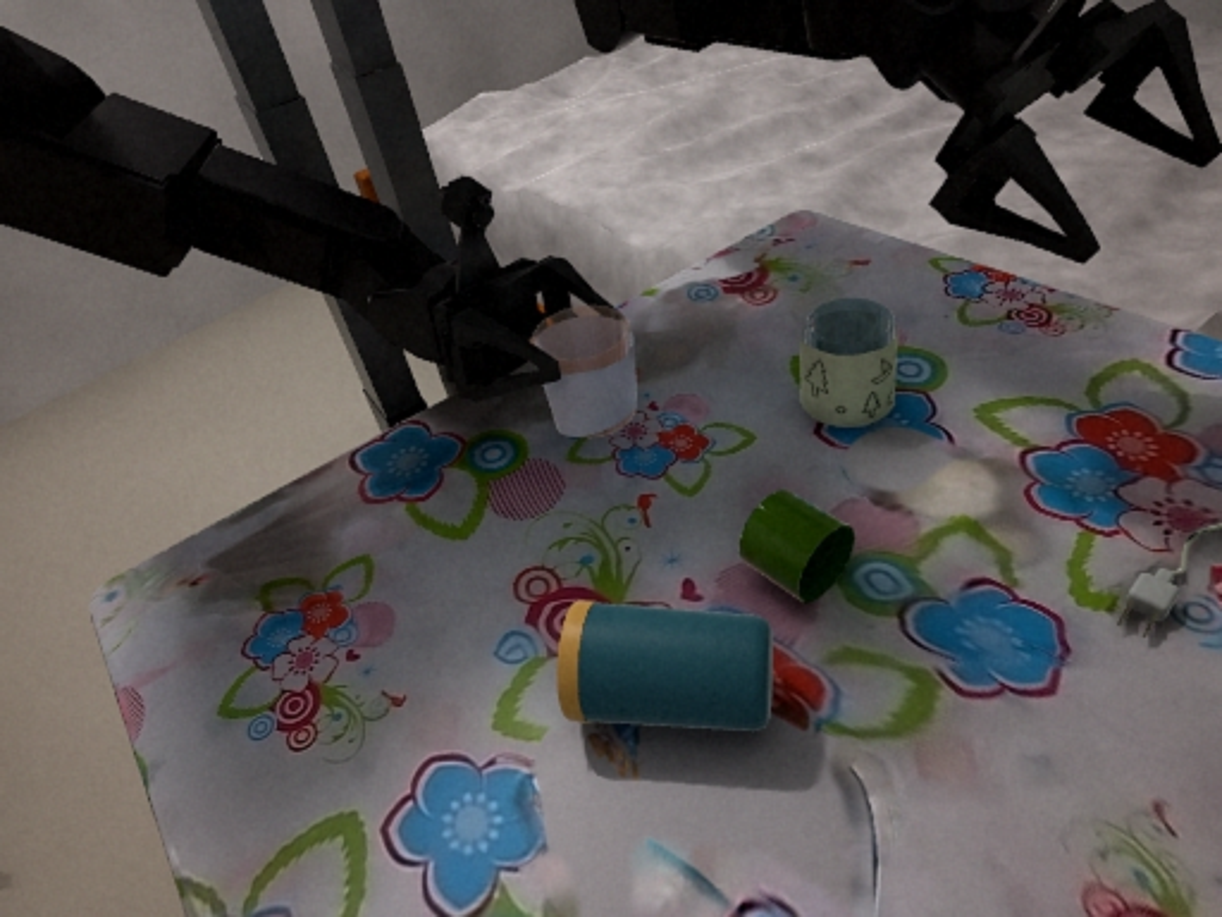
How do the glass cup at [836, 373] and the power plug at [1161, 591] compare, which is closer to the camera?
A) the glass cup B) the power plug
=> B
How do the teal cup at [657, 677] and the white cup at [607, 395] compare, which is closer to the camera?
A) the teal cup B) the white cup
=> A
check: width of the teal cup at [657, 677] < 0.08 metres?
A) No B) Yes
=> B
Give me the depth of the green cup at [807, 569].
A) 0.277 metres B) 0.148 metres C) 0.518 metres D) 0.968 metres
=> C
Can you estimate how wide the glass cup at [836, 373] actually is?
A) 0.065 metres B) 0.108 metres
=> A
